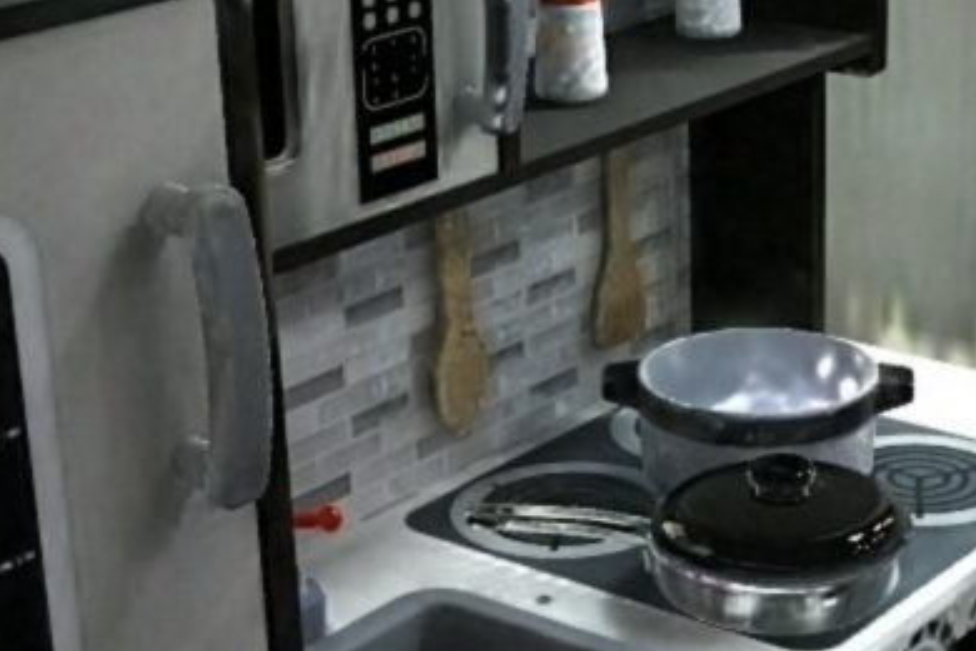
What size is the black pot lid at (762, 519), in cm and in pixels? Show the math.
Actual size: about 12.2 cm
Endpoints: (650, 519), (913, 519)
Size in pixels = 913 - 650 = 263 px
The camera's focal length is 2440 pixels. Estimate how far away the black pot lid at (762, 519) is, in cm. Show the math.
Distance from the camera = focal length * actual size / size in pixels = 2440 * 12.2 / 263 = 113.2 cm
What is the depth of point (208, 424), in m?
0.71
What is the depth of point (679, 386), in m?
1.30
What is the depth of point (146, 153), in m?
0.70
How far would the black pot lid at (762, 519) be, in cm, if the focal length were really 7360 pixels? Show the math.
Distance from the camera = focal length * actual size / size in pixels = 7360 * 12.2 / 263 = 341.4 cm
